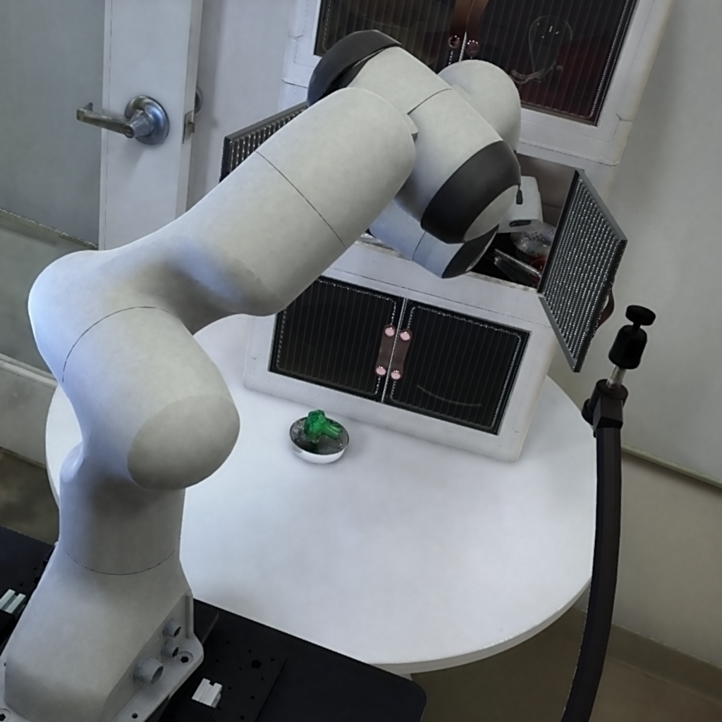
Measured point to point, pixel [204, 170] and the green toy broccoli @ [316, 427] are 2.4ft apart.
Measured from the camera, the green toy broccoli @ [316, 427] is 5.1ft away.
As the crow flies, pixel [169, 419] to pixel [8, 521] is 5.7ft.
The z-distance from the camera to pixel [169, 419] is 2.4ft.
From the viewpoint of this photo, pixel [8, 521] is 7.5ft away.
Pixel [617, 140] has a depth from the camera of 4.3ft.
Straight-line distance, pixel [395, 627] to pixel [617, 140]: 2.3ft.
Along the camera's viewing axis, pixel [395, 627] is 4.3ft out.
